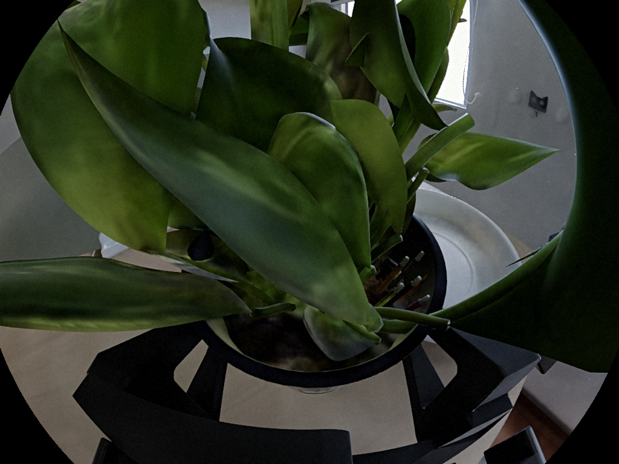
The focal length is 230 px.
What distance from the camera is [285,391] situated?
186 millimetres

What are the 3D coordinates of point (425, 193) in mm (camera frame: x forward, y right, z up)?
(379, 215, 71)

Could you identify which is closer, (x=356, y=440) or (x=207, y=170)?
(x=207, y=170)

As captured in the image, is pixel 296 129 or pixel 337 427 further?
pixel 337 427

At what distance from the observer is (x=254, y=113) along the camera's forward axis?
0.055 metres

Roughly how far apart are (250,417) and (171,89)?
0.245 m

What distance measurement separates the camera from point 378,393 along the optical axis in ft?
0.591

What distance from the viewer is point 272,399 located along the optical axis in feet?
0.588

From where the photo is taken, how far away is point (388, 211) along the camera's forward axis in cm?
6.2

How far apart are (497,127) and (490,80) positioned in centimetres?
13.0

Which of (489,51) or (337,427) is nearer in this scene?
(337,427)

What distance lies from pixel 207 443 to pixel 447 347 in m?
0.073

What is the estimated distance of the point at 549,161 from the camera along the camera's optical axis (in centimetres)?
31.6

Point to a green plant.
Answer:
[261,138]

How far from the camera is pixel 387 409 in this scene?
0.541ft

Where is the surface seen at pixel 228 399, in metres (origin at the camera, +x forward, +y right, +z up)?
(0.176, -0.081, -0.168)

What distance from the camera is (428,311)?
56 mm

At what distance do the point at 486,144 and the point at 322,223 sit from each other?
5.8 cm
